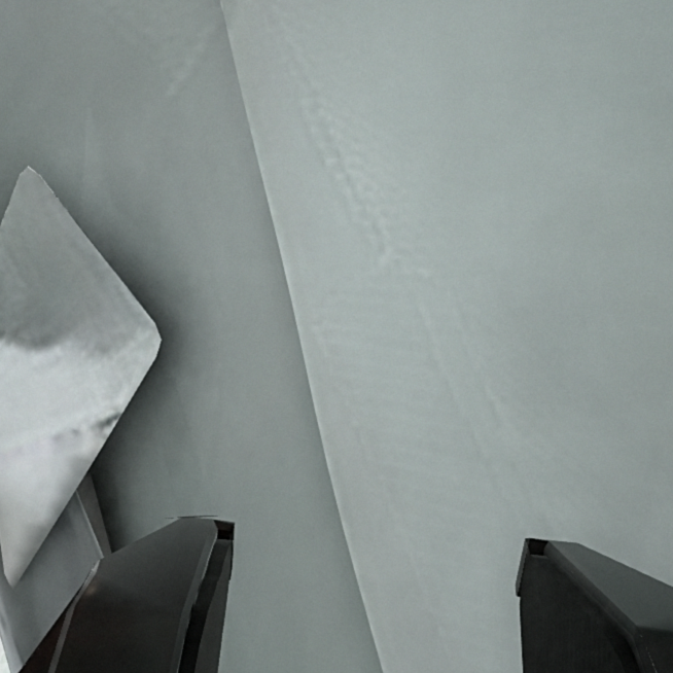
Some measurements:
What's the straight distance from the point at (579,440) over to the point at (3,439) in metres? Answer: About 0.074 meters
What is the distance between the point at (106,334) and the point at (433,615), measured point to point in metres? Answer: About 0.058 meters
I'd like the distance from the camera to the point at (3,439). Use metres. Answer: About 0.161 meters
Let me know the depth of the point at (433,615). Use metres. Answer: About 0.164 meters
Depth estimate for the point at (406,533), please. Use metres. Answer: About 0.164 meters
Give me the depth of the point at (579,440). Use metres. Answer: About 0.152 meters
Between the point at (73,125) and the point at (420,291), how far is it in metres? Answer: About 0.058 meters
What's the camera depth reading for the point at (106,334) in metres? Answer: About 0.163 meters
